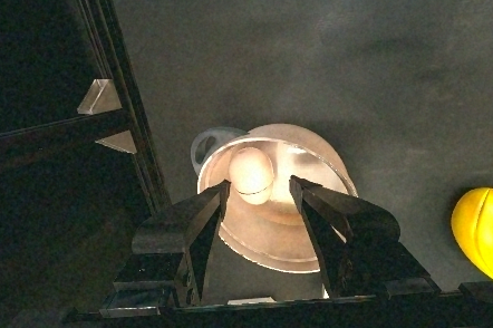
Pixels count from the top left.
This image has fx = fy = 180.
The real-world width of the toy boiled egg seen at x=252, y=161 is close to 1.4 in.
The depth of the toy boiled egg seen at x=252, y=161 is 5.6 in.
